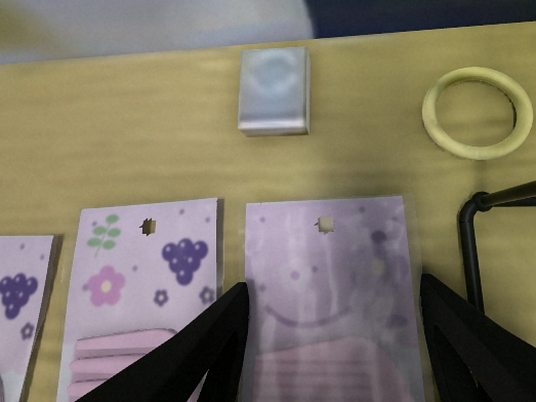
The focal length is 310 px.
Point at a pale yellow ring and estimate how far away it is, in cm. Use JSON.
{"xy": [455, 76], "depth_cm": 12.3}
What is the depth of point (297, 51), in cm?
12.8
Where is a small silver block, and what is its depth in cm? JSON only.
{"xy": [279, 112], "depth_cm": 12.2}
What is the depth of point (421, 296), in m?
0.10
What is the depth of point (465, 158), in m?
0.12
